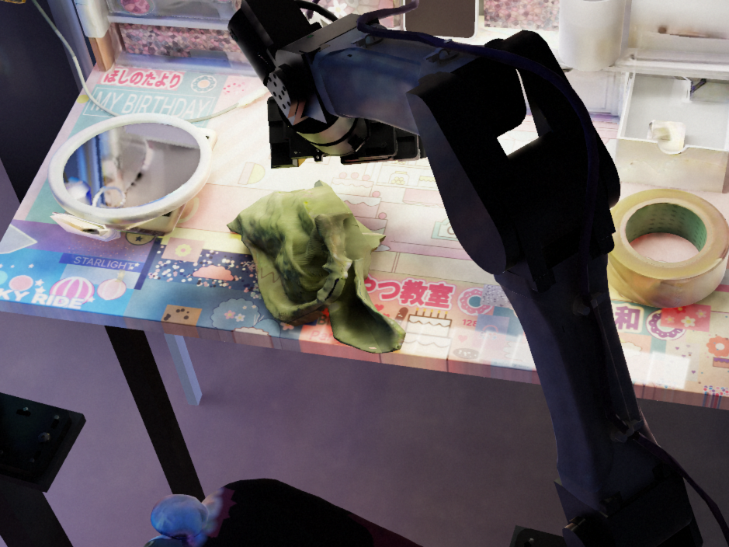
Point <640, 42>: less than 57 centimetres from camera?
No
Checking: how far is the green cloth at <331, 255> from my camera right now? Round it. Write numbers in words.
One hundred seventeen centimetres
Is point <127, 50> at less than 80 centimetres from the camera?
No
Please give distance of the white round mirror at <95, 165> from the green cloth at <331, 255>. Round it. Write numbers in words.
Thirty centimetres
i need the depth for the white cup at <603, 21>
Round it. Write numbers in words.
One hundred twenty-two centimetres
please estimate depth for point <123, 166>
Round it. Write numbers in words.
One hundred thirty centimetres
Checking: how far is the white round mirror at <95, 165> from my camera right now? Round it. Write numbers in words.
One hundred thirty centimetres
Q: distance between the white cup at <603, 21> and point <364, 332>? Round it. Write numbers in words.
Thirty-eight centimetres
